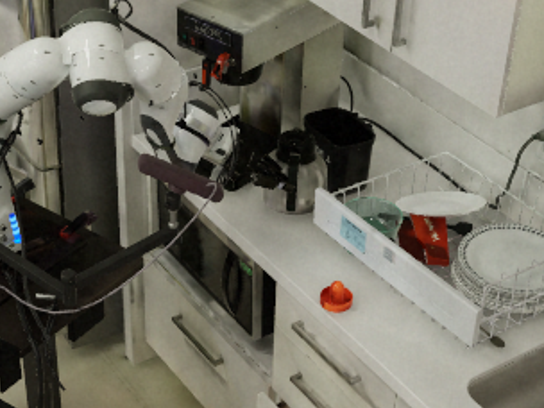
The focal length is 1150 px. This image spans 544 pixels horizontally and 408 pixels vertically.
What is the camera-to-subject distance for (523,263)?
2627mm

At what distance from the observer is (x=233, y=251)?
2.954 meters

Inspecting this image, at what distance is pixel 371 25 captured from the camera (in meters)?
2.585

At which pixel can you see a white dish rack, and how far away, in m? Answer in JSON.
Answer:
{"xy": [398, 276], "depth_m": 2.549}

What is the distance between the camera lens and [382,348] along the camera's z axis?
245.8 cm

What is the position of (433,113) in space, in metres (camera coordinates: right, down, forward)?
(0.426, -0.237, 3.020)

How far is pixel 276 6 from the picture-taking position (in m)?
2.820

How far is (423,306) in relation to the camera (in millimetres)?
2505

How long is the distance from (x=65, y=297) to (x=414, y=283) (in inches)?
32.41

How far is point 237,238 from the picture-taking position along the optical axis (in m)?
2.805

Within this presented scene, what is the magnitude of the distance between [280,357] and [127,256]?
840mm

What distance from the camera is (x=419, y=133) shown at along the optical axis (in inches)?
121.88

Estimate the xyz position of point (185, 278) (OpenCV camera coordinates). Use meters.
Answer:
(-0.249, 0.214, 3.288)
